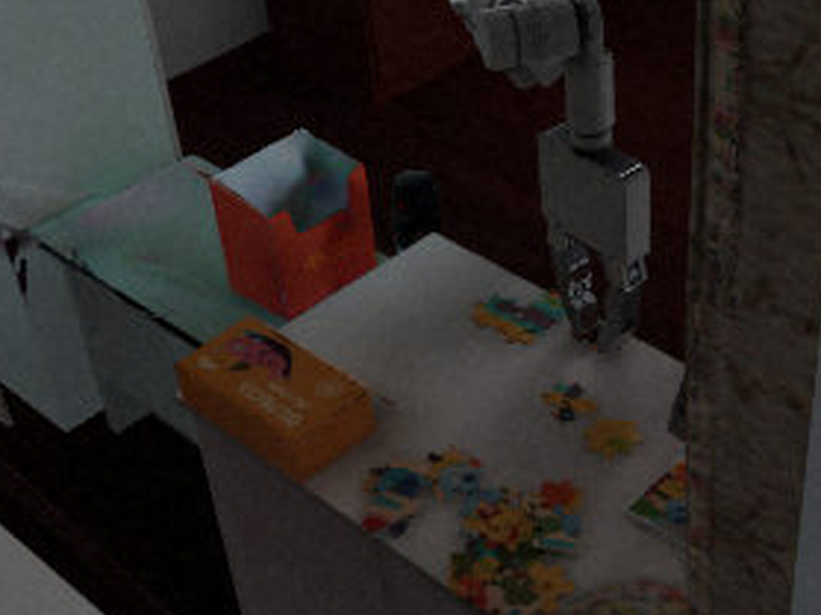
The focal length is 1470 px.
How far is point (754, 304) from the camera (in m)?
1.023
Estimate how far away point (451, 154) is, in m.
3.602
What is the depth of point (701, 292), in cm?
105.5
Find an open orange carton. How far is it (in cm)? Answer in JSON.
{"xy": [289, 257], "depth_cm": 231.8}
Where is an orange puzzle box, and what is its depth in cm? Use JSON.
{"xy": [281, 422], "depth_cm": 170.5}
